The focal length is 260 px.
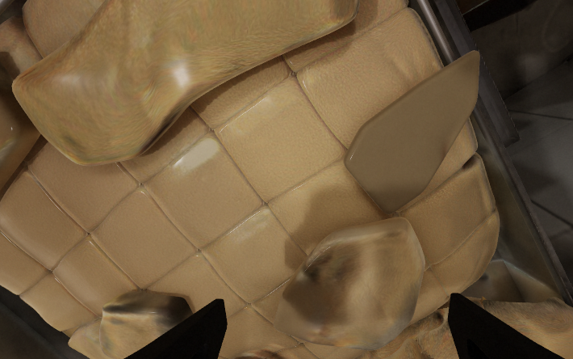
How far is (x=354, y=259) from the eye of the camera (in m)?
0.122

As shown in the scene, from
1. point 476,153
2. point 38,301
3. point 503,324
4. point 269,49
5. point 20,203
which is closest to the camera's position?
point 503,324

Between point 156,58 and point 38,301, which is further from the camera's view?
point 38,301

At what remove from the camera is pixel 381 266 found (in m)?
0.120

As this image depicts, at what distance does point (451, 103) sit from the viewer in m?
0.094

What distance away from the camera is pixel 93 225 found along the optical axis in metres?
0.157

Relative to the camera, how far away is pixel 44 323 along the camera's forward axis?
0.863ft

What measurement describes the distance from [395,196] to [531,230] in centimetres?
7.9

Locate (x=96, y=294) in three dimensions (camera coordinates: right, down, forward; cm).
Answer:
(-10.1, 6.3, 17.3)

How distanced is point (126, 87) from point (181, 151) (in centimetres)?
3.3

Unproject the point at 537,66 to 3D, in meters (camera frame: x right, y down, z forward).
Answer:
(1.098, -0.489, 0.892)

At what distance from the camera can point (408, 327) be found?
6.36 inches

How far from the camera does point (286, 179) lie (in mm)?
126

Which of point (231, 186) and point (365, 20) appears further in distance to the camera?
point (231, 186)

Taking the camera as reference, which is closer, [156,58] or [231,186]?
[156,58]

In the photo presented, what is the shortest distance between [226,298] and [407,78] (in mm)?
147

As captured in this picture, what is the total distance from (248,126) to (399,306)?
0.115 meters

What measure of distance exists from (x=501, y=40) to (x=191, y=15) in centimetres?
135.1

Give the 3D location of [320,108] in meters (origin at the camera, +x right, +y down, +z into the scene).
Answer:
(0.017, -0.032, 0.111)

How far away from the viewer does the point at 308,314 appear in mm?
136

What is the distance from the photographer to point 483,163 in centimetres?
11.6

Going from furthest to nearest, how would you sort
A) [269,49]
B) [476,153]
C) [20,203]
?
[20,203]
[476,153]
[269,49]

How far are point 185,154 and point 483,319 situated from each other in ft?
0.437
